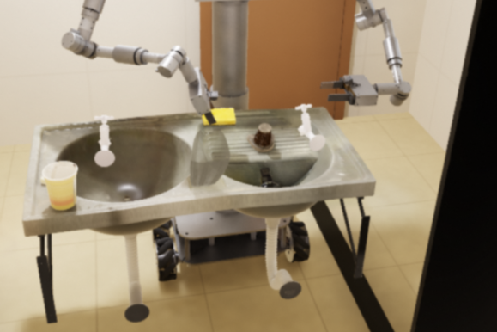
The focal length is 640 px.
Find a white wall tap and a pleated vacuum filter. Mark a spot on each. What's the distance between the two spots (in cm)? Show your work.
White wall tap: at (314, 140), depth ≈ 193.4 cm
Pleated vacuum filter: at (263, 131), depth ≈ 234.5 cm
Difference in the image plane ≈ 16.2 cm
Depth difference = 234.5 - 193.4 = 41.1 cm
Distance = √(difference in the image plane² + depth difference²) = √(16.2² + 41.1²) = 44.2 cm
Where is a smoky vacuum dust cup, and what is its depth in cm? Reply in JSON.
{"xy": [207, 168], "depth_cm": 191.5}
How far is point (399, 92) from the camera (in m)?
2.335
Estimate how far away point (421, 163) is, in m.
3.758
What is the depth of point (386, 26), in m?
2.497
